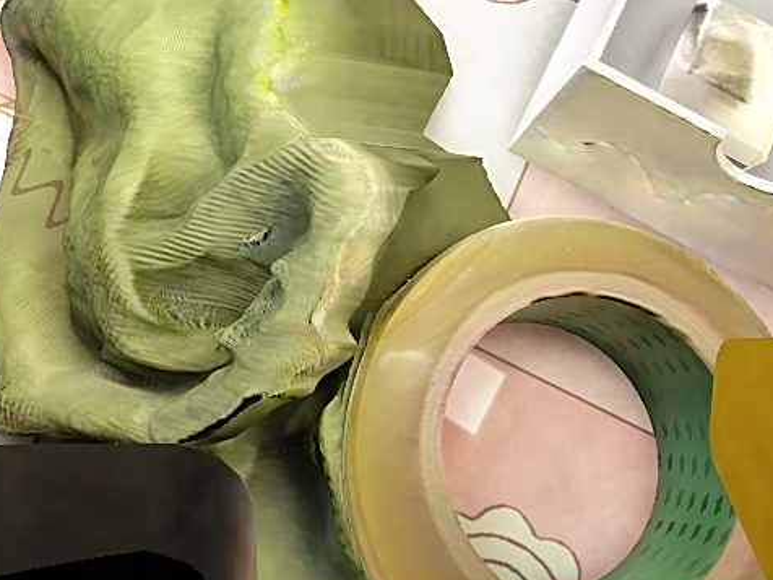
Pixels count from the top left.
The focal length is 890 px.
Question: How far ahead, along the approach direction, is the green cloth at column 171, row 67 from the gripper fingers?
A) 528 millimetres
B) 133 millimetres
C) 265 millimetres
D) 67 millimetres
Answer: B

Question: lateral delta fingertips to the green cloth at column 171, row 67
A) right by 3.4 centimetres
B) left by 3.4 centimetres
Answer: B

